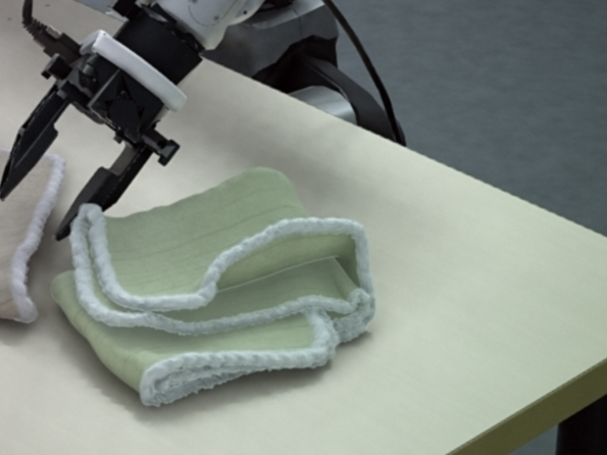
What's the camera depth reading for the green towel located at (153, 293), in m? Leave out the unit.
1.28
Estimate depth: pixel (213, 30). Report lengths in m. Leave out the unit.
1.33
What's the depth of pixel (467, 354) in this frame, in m? Leave out the unit.
1.28
Checking: how far is pixel (548, 188) from my camera right now, in m? Leave out the unit.
3.12
So how far away from us is pixel (389, 330) in this picture, in m? Leave out the unit.
1.30
